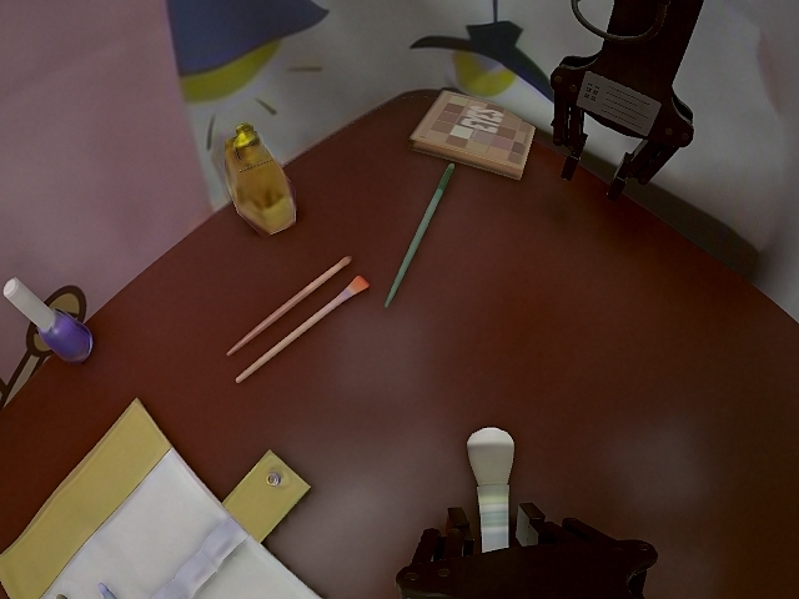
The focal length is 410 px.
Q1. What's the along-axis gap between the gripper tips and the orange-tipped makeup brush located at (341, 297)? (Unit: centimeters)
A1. 7.9

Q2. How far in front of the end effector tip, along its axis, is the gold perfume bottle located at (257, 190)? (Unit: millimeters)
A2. 68

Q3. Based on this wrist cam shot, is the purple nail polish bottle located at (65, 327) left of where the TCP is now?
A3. yes

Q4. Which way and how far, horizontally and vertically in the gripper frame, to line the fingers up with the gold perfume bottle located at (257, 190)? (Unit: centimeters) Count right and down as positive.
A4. -13.9, -19.1

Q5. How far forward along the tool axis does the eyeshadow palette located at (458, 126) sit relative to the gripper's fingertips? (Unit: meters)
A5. 0.147

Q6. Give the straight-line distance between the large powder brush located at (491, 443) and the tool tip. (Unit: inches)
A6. 1.8

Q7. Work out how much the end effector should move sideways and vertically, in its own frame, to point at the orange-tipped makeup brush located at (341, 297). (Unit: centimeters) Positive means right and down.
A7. -8.0, -11.8

